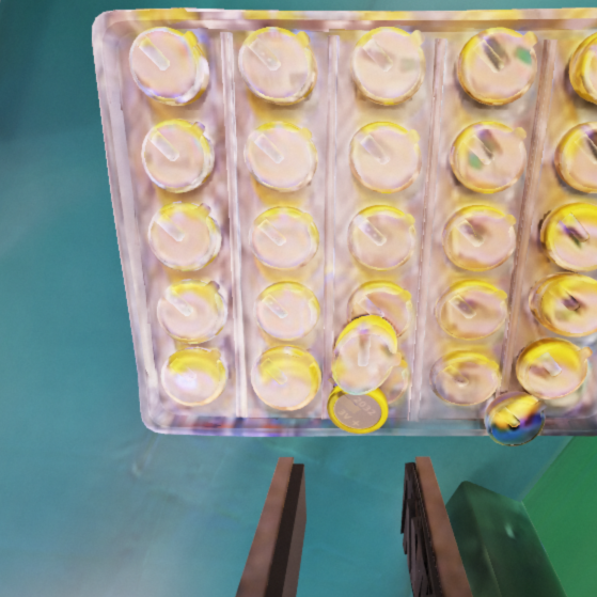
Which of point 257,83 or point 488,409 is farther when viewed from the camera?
point 488,409

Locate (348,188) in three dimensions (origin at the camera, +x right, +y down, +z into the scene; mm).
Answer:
(16, -36, 92)

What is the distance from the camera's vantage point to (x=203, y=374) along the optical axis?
12.4 cm

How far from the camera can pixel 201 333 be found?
0.12 metres

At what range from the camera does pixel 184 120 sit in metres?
0.09

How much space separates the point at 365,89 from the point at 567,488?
0.892ft

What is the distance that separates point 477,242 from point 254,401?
9.6cm

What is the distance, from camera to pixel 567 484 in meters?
0.21

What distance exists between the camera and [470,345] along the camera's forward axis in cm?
10.8

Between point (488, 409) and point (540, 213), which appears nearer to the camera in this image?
point (540, 213)

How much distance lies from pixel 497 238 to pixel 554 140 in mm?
34

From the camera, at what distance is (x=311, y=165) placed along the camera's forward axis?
0.287 ft

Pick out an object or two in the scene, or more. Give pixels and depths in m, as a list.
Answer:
- yellow rimmed round module (342,412): 0.120 m

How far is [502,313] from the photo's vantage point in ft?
0.32

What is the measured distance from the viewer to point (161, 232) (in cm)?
10.5

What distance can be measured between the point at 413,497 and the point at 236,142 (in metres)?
0.11

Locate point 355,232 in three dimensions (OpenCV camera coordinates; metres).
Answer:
(0.018, -0.023, 0.094)
